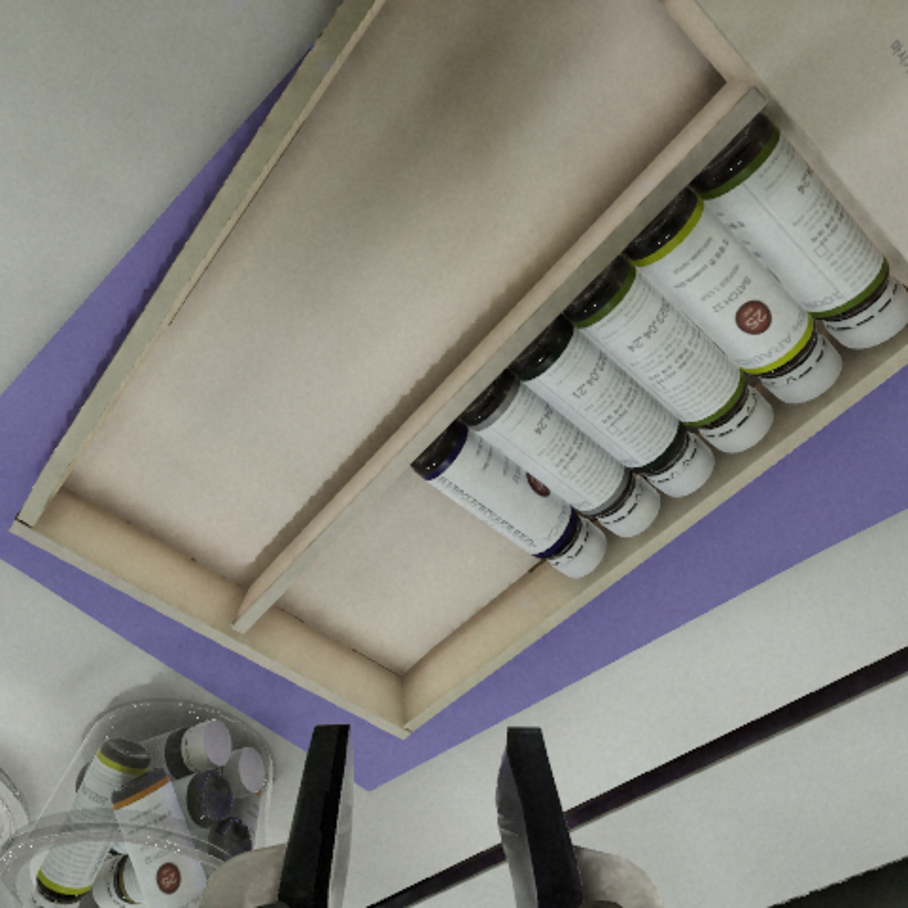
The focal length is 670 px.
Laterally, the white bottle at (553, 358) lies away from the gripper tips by four centimetres to the right.
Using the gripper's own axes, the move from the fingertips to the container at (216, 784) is nine centimetres to the left, thirteen centimetres down and thirteen centimetres forward.
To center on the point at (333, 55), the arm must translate left.
